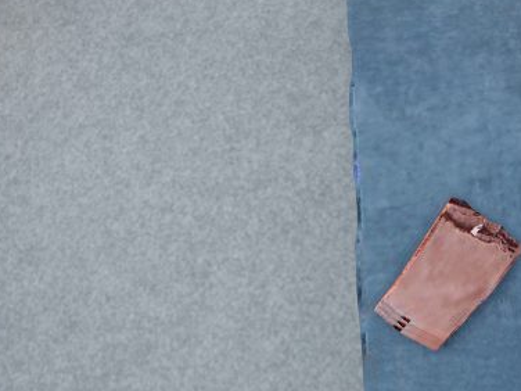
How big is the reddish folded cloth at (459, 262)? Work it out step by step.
True span ≈ 18.2 cm
Endpoints: (408, 337), (489, 220)
Span in the image = √((489 − 408)² + (337 − 220)²) = 142 px
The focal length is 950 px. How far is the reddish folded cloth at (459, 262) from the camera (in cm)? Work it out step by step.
Distance from the camera = focal length × true span / span in the image = 950 × 18.2 / 142 = 121.8 cm
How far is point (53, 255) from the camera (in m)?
2.215
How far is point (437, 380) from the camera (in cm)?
116.1
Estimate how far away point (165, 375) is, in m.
2.026
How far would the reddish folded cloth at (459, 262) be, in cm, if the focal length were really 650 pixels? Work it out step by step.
Distance from the camera = focal length × true span / span in the image = 650 × 18.2 / 142 = 83.3 cm
